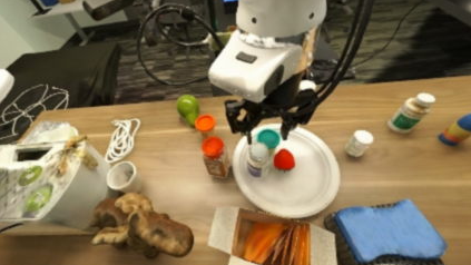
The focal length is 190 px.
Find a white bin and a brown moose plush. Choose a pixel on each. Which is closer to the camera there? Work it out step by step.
White bin: pixel (52, 193), depth ≈ 32.1 cm
Brown moose plush: pixel (136, 223), depth ≈ 25.2 cm
Comparison: 25.2 < 32.1
Closer: brown moose plush
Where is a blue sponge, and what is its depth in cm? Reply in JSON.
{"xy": [413, 239], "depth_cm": 26.1}
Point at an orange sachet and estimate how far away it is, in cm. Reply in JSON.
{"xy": [258, 232], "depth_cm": 34.0}
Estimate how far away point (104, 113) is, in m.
0.650
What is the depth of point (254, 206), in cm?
39.5
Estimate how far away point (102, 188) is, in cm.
40.2
